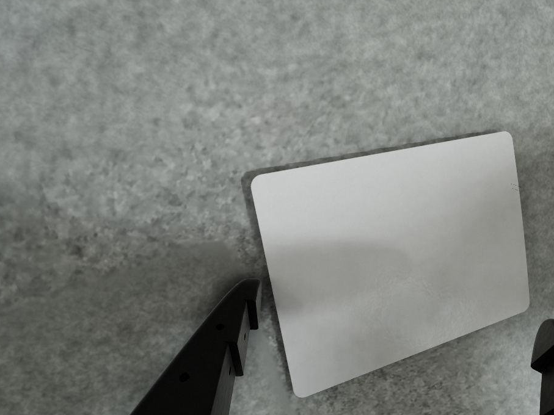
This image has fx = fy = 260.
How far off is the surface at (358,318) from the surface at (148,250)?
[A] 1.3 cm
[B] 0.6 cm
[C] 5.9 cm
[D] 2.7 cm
C

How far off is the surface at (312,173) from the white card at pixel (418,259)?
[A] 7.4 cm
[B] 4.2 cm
B

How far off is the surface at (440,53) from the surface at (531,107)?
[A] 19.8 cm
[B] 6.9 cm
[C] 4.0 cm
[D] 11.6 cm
C

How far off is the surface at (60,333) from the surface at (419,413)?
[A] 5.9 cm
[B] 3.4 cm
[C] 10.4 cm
C

